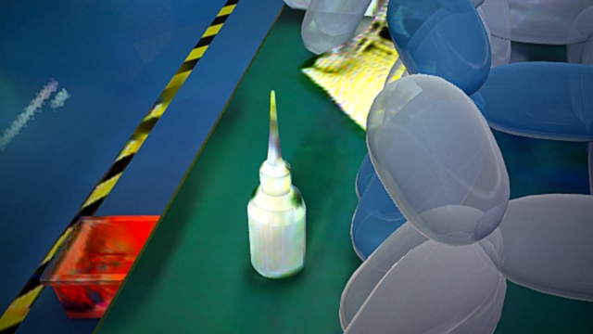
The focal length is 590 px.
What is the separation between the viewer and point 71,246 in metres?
1.300

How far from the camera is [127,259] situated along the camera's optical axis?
140.3 centimetres

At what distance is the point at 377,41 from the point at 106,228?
3.160 feet

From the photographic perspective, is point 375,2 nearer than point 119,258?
Yes

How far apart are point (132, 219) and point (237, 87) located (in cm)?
87.6

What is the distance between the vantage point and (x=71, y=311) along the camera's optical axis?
4.198 feet

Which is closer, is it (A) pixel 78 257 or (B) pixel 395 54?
(B) pixel 395 54

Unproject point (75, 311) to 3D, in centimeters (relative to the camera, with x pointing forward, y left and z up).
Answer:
(128.0, 47.6, -31.0)

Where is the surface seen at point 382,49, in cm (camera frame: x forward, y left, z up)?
(55.8, -8.0, 11.0)

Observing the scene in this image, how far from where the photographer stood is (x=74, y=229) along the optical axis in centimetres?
131.3

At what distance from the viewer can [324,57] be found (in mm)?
574

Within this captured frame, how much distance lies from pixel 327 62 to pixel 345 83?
49 millimetres

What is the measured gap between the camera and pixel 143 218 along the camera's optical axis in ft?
4.404

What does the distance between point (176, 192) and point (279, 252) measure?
115 mm

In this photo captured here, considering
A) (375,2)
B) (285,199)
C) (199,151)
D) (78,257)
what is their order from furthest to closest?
(78,257)
(375,2)
(199,151)
(285,199)

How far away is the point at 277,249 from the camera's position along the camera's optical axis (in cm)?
34.4

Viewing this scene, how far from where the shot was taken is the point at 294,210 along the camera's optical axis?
334mm
